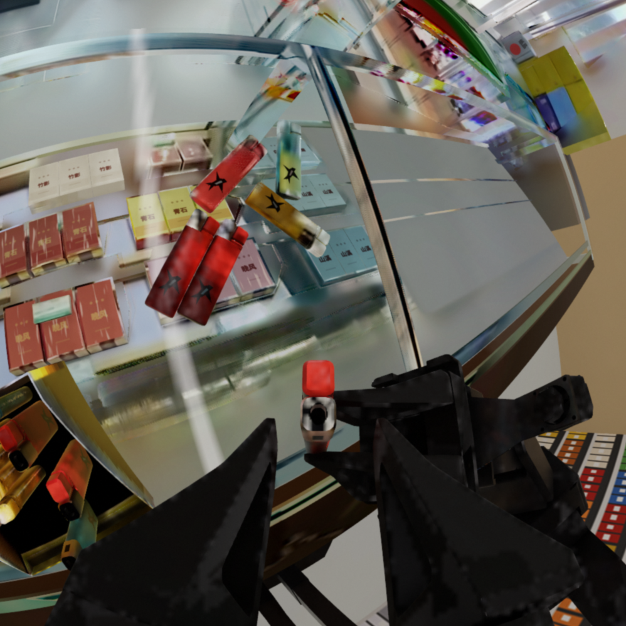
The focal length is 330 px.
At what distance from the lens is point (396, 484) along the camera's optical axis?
7.3 centimetres

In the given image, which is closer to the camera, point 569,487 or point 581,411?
point 581,411

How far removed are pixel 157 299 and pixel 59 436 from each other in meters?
0.120

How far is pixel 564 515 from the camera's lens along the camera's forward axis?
280 millimetres

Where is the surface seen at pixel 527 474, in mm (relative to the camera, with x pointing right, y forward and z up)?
(207, 246, -160)

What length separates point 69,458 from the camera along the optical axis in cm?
13.8

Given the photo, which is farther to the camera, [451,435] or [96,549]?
[451,435]

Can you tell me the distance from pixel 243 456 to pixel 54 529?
21.8 centimetres

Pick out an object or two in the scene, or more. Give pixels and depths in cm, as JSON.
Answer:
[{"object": "teal yellow lighter", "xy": [290, 150], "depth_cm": 27.0}, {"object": "red lighter", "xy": [323, 424], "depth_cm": 8.7}, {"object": "yellow boxes", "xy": [551, 88], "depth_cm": 110.0}]

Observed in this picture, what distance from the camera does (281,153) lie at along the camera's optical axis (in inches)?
10.45

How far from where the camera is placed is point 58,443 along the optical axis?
0.528ft

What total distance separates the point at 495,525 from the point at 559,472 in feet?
1.310

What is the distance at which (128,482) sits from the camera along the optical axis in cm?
16.7

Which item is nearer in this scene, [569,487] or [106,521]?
[106,521]

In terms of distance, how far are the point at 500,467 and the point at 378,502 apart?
183 millimetres

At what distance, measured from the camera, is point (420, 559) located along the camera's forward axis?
71 mm

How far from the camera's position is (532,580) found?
2.8 centimetres

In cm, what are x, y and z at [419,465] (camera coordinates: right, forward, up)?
(2.5, 6.9, -3.6)
